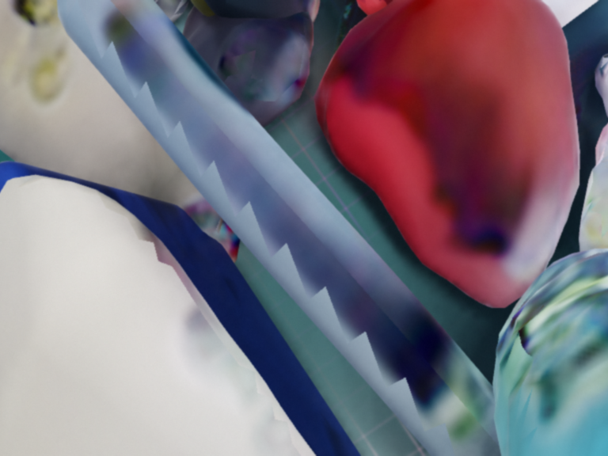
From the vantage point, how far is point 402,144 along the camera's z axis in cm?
28.9

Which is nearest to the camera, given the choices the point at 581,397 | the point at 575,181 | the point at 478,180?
the point at 581,397

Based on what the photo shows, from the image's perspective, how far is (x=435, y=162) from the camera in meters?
0.285

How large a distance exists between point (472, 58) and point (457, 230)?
87 mm

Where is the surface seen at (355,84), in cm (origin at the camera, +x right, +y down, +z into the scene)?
(2.8, -7.5, 29.8)

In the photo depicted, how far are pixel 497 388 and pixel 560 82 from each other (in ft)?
0.543

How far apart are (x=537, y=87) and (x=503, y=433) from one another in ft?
0.565

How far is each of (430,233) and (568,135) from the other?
0.090 metres

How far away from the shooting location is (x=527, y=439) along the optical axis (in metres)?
0.184

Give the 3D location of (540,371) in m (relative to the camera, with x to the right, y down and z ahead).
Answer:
(0.081, 0.049, 0.193)

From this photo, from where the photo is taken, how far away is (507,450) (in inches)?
8.07

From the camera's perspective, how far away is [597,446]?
163 millimetres

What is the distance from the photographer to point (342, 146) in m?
0.307

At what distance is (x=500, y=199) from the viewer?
0.286 meters

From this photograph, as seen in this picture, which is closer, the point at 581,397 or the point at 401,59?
the point at 581,397

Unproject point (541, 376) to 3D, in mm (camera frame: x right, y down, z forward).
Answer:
(81, 50, 191)

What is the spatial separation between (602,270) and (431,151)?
101mm

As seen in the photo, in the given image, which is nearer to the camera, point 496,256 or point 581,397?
point 581,397

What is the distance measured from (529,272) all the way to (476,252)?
31mm

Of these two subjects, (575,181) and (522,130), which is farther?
(575,181)

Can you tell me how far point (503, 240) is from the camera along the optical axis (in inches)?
11.37

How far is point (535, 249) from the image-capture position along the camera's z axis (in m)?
0.291

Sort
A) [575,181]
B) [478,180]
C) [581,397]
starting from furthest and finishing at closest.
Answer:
[575,181] → [478,180] → [581,397]
